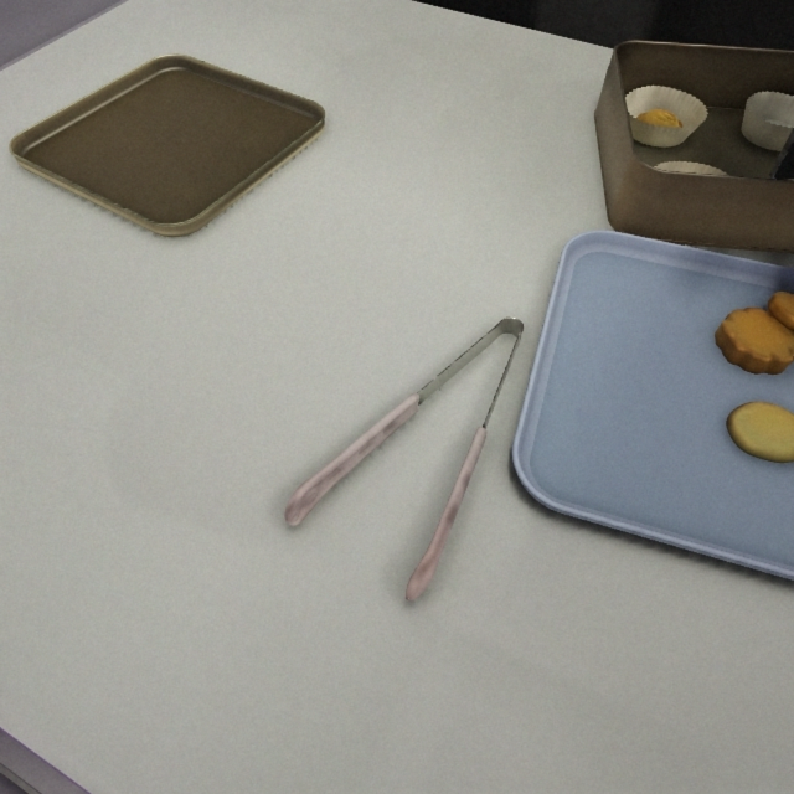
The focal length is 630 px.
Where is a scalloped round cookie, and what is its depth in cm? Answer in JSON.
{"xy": [761, 336], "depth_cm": 36.9}
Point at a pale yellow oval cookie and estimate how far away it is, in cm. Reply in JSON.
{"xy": [767, 422], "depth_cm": 34.0}
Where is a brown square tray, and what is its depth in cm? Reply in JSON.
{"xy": [129, 150], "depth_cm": 50.2}
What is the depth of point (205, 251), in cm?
43.5
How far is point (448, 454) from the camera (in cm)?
34.1
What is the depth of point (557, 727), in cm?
26.3
